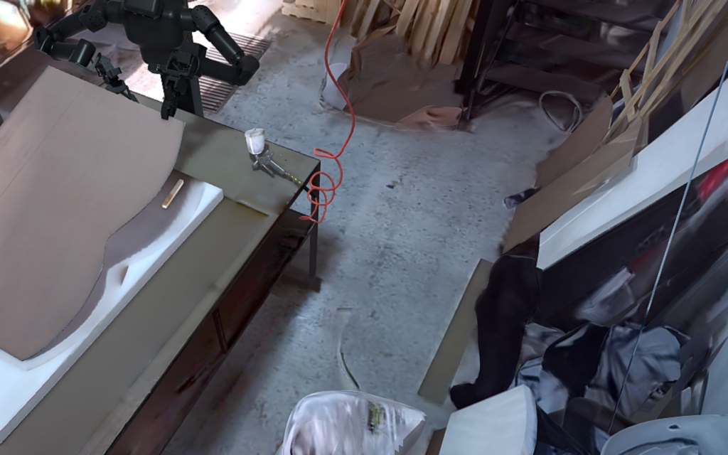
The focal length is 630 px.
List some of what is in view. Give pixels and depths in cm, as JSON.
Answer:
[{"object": "spray gun", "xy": [257, 145], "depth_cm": 283.4}, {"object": "red air hose", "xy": [335, 157], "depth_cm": 192.1}]

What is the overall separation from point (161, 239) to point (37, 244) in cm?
43.8

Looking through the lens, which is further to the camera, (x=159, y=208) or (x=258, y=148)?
(x=258, y=148)

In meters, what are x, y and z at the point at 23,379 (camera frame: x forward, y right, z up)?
(2.090, -1.121, -0.503)

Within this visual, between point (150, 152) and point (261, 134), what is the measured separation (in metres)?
0.572

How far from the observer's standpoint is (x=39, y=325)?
2.173 metres

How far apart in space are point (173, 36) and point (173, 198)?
0.736 meters

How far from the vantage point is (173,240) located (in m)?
2.523

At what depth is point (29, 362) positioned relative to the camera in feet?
6.999

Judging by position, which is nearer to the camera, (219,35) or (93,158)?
(93,158)

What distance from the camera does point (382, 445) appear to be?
88.65 inches

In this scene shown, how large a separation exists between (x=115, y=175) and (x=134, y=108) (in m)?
0.295

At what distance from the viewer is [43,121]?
8.213 ft

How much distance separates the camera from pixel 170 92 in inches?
95.89

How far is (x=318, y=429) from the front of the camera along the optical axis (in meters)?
2.158

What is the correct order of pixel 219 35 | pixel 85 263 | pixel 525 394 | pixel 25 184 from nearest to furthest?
1. pixel 85 263
2. pixel 25 184
3. pixel 525 394
4. pixel 219 35

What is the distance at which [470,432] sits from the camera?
8.890ft

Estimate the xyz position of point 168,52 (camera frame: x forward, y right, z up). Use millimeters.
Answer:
(2901, -896, 799)
